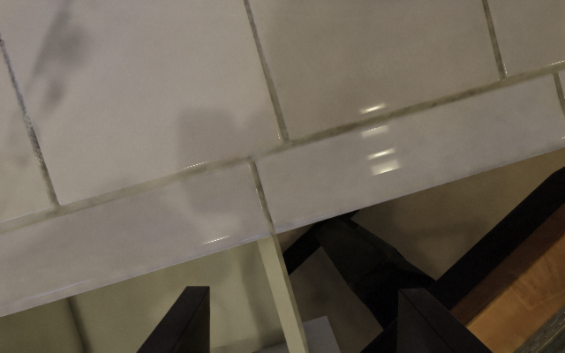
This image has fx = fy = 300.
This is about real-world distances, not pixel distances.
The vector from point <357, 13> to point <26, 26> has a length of 15 cm.
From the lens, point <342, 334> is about 110 cm away.
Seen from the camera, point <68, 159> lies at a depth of 14 cm.
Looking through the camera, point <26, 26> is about 14 cm away.
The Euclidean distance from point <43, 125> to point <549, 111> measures 24 cm.
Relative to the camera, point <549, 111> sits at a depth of 15 cm.
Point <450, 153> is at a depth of 15 cm.
